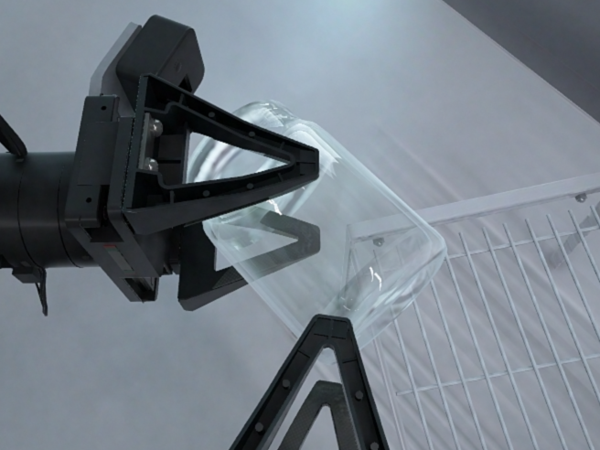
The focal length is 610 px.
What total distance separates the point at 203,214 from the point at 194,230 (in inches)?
3.57

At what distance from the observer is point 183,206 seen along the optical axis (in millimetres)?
239

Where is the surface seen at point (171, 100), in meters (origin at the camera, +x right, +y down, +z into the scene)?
(-0.055, -0.054, 0.263)

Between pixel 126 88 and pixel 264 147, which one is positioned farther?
pixel 126 88

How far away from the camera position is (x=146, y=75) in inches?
10.17

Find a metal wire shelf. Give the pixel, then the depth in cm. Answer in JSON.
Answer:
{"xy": [585, 187], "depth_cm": 45.4}

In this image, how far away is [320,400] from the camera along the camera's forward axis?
316 mm

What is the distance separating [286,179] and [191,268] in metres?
0.097

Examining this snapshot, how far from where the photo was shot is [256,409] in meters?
0.210

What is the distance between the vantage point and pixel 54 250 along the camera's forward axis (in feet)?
0.917

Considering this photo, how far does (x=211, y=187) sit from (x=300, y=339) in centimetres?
7.1

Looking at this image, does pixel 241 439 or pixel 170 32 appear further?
pixel 170 32

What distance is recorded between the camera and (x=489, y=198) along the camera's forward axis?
454 mm

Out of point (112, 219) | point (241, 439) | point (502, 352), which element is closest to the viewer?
point (241, 439)

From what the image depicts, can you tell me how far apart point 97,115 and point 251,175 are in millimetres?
73

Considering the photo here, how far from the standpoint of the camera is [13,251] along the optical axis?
280 millimetres

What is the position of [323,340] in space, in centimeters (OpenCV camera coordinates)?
(0.9, 4.3, 22.7)

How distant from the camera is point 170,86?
0.260 m
